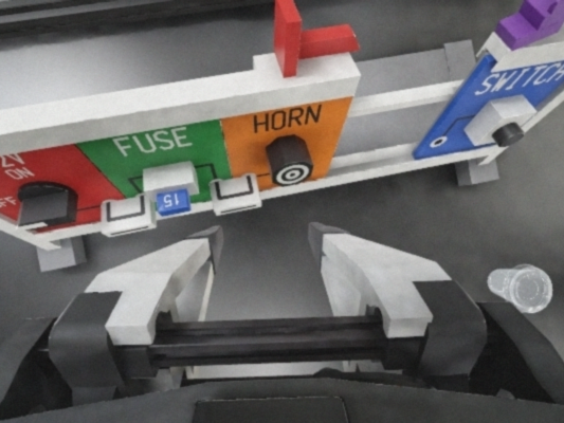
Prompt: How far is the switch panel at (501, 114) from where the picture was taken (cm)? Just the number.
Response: 20.4

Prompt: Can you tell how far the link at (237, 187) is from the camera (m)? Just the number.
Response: 0.212

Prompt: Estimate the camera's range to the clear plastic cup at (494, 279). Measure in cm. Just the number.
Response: 30.9

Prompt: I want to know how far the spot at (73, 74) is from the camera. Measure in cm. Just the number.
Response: 26.3

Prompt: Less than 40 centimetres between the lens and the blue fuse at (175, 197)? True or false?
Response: True.

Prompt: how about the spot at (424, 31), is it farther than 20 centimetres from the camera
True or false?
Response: True.

